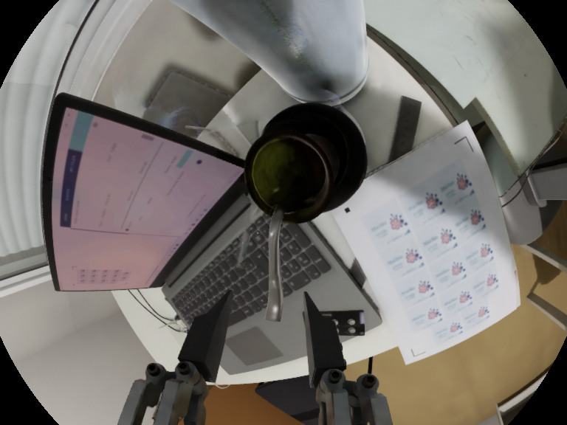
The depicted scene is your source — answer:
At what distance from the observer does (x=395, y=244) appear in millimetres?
228

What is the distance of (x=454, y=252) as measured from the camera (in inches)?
7.93

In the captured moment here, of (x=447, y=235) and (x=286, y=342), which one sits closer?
(x=447, y=235)

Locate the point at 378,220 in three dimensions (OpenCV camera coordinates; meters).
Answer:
(0.111, 0.009, 0.232)

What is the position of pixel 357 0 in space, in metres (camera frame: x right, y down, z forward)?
(0.046, -0.132, 0.079)

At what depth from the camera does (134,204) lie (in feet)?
0.616

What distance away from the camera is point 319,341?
80 millimetres

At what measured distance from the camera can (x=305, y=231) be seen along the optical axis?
10.00 inches

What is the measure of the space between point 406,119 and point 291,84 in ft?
0.457

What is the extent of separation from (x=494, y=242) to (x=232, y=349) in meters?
0.460

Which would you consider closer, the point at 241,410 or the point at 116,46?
the point at 116,46

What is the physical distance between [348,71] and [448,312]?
31.9cm

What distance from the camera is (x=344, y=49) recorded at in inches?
4.72

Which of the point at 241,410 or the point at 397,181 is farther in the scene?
the point at 241,410

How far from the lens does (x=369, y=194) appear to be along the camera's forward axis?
0.231 metres

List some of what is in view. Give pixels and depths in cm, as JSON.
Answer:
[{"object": "ruler", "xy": [407, 109], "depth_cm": 20.1}, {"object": "white window", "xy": [97, 61], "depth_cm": 13.9}, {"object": "printed sticker sheet", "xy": [416, 209], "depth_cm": 21.4}, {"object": "dark brown cup", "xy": [296, 153], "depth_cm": 15.7}, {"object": "slender metal utensil", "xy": [271, 308], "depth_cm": 14.1}]

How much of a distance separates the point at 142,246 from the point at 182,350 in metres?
0.237

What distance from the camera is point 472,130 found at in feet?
0.555
